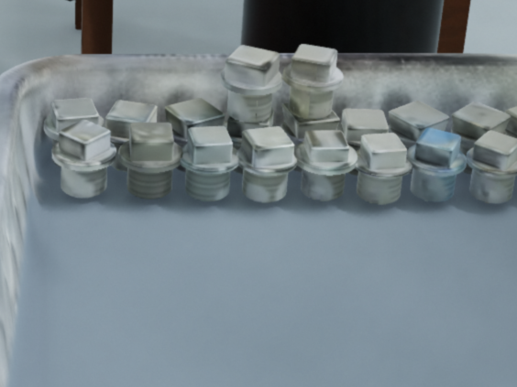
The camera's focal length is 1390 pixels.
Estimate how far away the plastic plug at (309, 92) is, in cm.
62.8
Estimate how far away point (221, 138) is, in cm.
59.2
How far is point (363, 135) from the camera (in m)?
0.608
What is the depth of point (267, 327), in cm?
51.9
